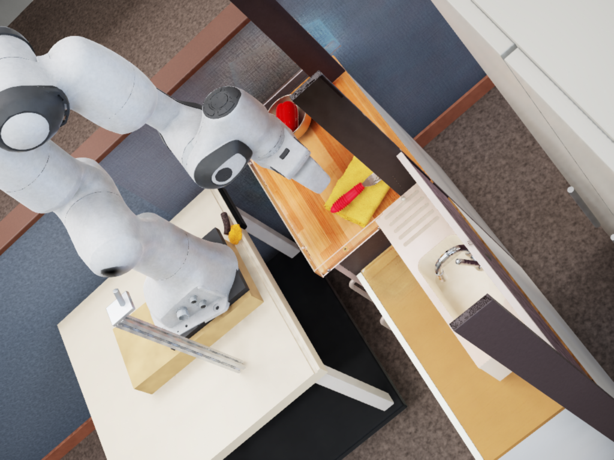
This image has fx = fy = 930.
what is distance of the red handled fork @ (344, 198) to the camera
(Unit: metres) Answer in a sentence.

Looking through the camera, the red handled fork @ (344, 198) is about 1.78 metres away.

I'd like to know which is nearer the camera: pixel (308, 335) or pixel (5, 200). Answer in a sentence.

Looking at pixel (308, 335) and pixel (5, 200), what sits nearer the lens is pixel (308, 335).

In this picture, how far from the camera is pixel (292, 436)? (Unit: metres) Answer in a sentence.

From the lens, pixel (292, 436) is about 2.14 metres away.

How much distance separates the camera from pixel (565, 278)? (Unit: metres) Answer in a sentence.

Judging by eye, pixel (565, 278) is 2.03 metres from the camera.

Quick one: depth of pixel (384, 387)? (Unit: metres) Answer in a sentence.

The z-distance from the camera to pixel (384, 387) is 2.06 metres.

